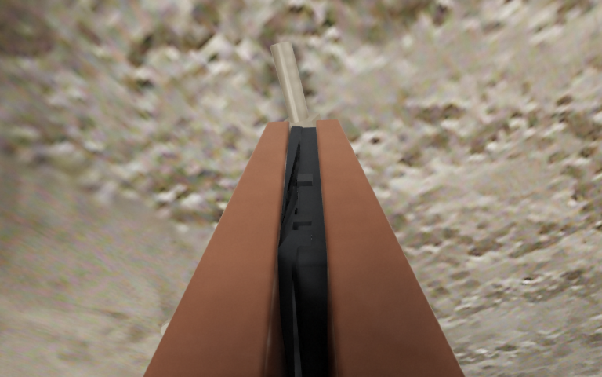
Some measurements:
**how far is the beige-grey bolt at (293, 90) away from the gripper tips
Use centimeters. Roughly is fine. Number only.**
4

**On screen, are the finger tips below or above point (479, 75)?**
below

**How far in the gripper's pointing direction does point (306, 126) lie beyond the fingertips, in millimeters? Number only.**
32

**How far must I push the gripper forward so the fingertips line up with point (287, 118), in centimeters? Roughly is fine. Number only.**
4

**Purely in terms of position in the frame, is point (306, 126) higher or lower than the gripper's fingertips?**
higher

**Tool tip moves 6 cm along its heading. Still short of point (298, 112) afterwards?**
no

